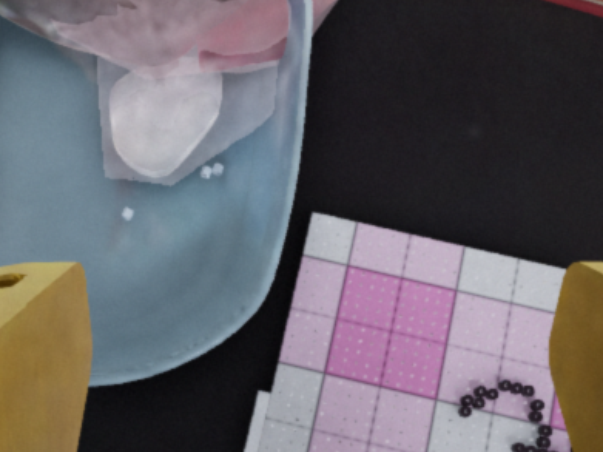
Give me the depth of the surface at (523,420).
20.5 centimeters
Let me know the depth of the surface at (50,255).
20.9 centimeters
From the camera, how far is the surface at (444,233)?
22.0 centimeters
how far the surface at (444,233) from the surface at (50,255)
9.8 centimeters
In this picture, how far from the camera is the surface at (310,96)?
22.7 centimeters
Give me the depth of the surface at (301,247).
21.6 centimeters
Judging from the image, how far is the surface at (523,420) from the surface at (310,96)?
9.6 centimeters
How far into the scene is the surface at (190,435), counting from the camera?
20.3 centimeters
